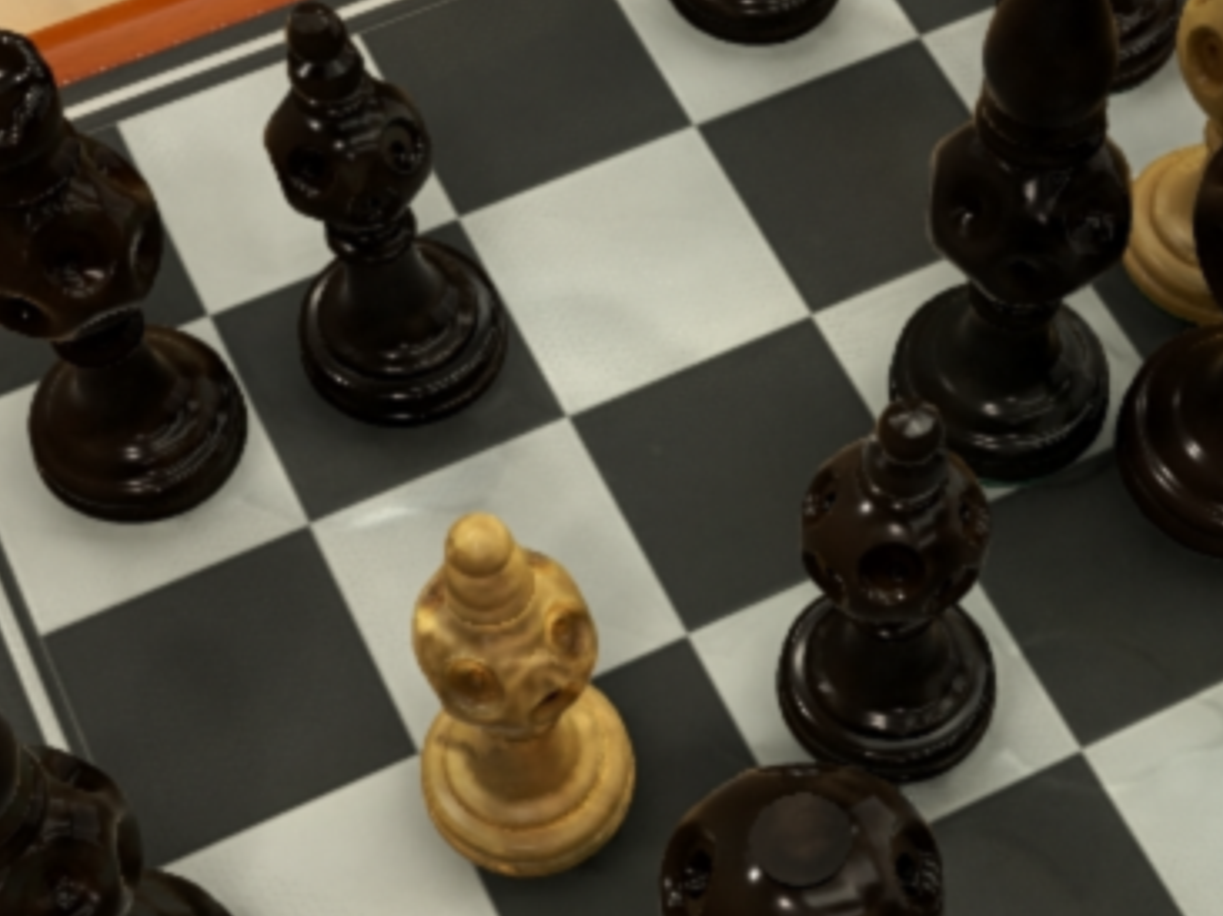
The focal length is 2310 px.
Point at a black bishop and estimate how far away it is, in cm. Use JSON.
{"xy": [1027, 359], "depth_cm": 31.9}
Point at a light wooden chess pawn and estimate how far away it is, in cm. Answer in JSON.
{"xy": [519, 760], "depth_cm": 29.0}
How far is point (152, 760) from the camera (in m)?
0.309
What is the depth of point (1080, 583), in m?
0.323
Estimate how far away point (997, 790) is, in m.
0.309
